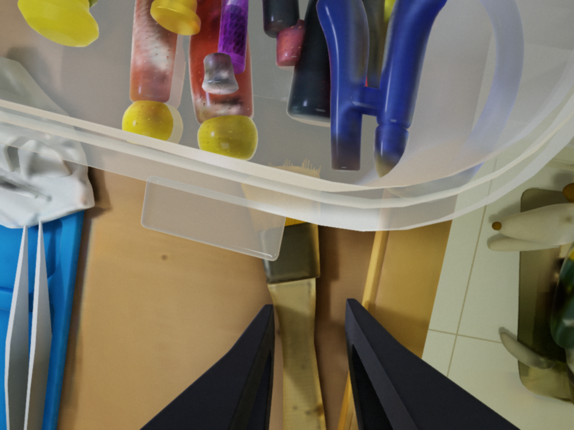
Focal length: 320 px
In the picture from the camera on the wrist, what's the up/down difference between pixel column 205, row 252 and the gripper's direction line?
Up by 0.7 inches.
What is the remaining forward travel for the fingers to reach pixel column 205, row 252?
~0.5 inches.
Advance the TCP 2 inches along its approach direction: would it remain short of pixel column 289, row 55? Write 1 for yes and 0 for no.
0
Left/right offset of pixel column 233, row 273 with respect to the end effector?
Left by 1.1 inches.
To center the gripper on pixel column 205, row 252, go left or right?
Left.
